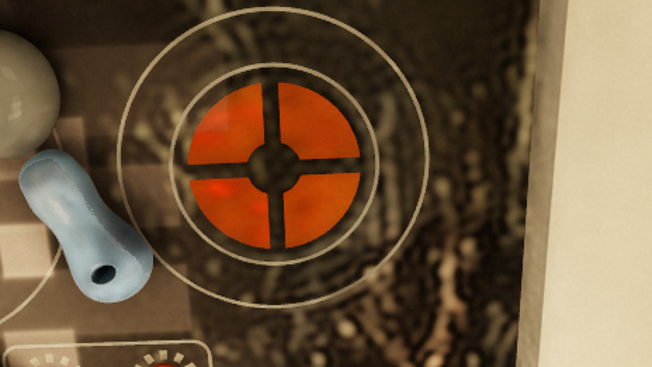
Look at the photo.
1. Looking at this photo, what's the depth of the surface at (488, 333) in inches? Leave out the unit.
9.7
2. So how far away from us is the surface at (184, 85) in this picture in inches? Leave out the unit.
8.6
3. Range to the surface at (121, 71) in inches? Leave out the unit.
8.5
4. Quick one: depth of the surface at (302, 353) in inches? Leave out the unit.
9.7
